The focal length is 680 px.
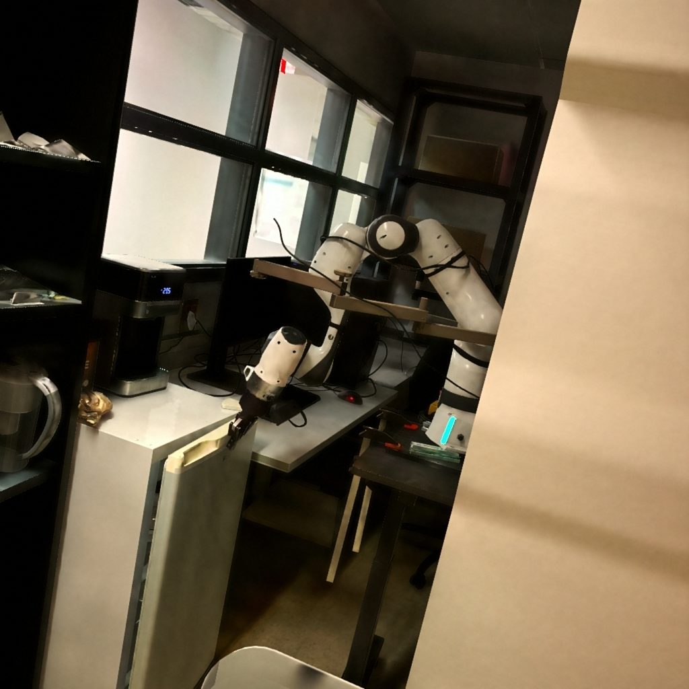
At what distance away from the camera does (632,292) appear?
0.790 metres

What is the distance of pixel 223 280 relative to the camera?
7.779ft

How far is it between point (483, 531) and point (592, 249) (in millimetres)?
387

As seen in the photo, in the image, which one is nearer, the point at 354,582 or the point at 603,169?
the point at 603,169

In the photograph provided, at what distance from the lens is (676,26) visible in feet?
2.352

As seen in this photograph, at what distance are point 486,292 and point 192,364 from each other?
5.269 feet

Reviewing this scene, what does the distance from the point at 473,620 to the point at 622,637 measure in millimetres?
187

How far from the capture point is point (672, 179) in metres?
0.762

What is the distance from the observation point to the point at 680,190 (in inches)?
29.93

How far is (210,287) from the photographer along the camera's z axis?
290.6cm

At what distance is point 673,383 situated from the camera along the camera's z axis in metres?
0.790

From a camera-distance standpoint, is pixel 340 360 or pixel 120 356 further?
pixel 340 360

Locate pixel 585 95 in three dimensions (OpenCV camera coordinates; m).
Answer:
(0.276, -0.285, 0.782)

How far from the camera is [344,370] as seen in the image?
3006 mm

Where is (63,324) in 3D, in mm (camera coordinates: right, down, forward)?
(-652, -46, 1585)

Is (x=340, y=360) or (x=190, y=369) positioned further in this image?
(x=340, y=360)

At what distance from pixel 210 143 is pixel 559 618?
2.180 metres
